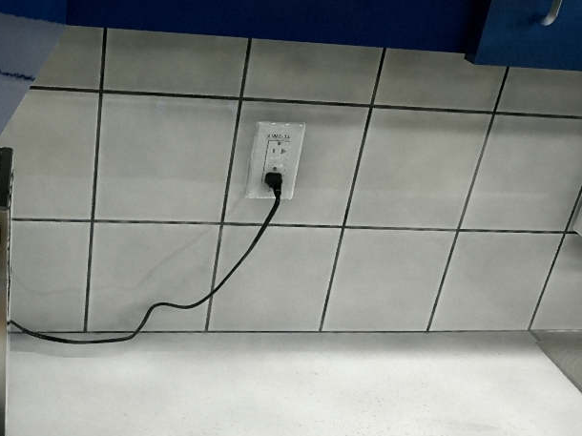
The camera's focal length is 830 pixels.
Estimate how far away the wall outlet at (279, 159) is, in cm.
131.4
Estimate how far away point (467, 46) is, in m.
0.845
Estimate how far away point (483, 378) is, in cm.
137.2
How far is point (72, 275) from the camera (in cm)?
129.8
